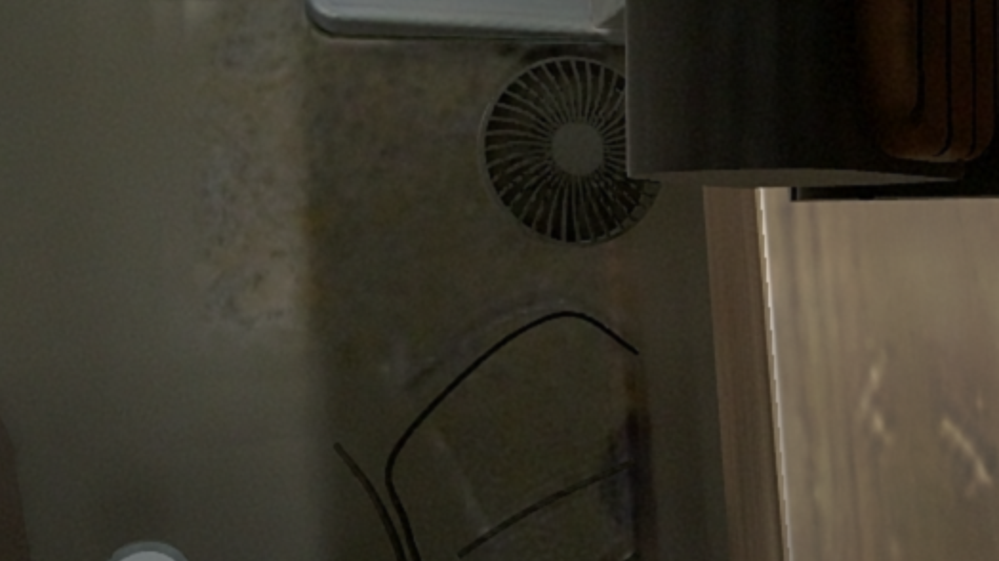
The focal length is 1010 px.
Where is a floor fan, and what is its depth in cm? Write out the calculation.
Location: (542, 113)
Edge pixels: (530, 65), (594, 245)
Span in pixels = √((594 - 530)² + (245 - 65)²) = 191 px
True span ≈ 20.7 cm
Depth = focal length · true span / span in pixels = 1010 · 20.7 / 191 = 109.5 cm
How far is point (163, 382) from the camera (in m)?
0.971
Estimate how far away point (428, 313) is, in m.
1.081
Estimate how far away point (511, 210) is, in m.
1.073
